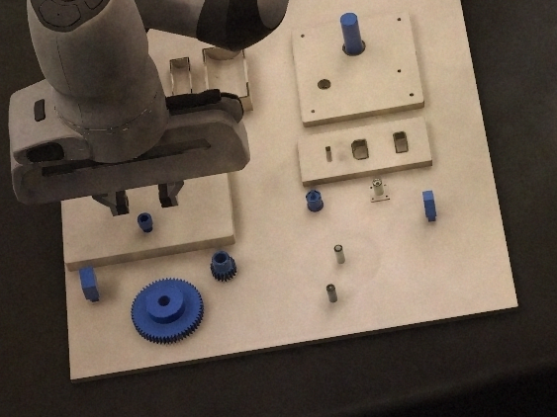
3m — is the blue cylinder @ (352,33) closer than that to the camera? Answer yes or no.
Yes.

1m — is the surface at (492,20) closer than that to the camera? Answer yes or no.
No.

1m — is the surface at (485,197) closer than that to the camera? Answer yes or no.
No.

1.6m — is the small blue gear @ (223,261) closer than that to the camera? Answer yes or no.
No.

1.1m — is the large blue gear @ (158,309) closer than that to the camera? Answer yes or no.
No.

